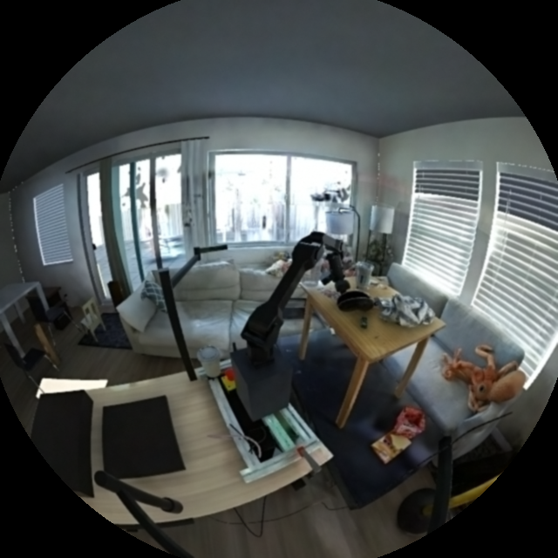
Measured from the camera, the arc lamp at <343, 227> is 213.7 cm away.
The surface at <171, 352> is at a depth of 159.0 cm.
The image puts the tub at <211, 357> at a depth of 68.5 cm.
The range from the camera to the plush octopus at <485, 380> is 64.2 cm.
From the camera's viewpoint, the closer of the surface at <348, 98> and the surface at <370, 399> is the surface at <370, 399>.
